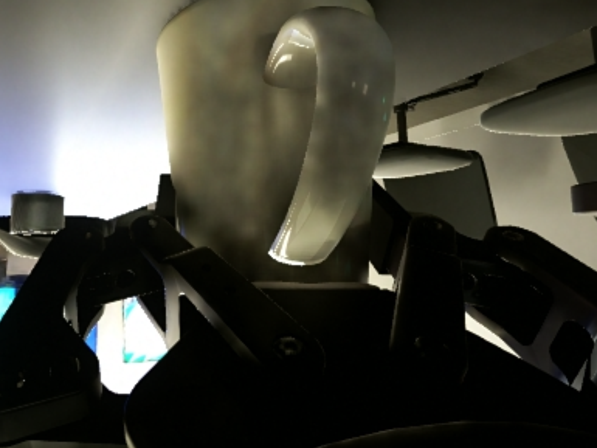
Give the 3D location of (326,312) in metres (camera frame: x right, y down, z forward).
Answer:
(0.004, 0.019, 0.099)

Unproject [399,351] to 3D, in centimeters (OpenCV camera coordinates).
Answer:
(1.5, 2.1, 8.2)

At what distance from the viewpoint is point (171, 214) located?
124 mm

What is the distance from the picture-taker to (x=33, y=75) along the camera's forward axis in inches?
6.22

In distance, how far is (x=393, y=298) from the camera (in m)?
0.109

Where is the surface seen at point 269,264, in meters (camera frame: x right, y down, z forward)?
(-0.011, 0.011, 0.123)

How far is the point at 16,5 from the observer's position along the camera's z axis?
109mm

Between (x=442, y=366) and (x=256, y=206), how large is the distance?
0.061 metres

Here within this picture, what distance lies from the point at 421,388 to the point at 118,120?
0.220 metres

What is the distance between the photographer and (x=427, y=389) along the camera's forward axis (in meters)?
0.081

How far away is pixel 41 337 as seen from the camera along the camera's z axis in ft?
0.233

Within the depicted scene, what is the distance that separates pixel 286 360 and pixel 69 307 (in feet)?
0.160

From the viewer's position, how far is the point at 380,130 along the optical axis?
94 millimetres

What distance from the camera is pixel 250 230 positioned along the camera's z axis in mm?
123

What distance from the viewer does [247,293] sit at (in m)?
0.088

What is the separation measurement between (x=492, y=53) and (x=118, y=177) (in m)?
0.368
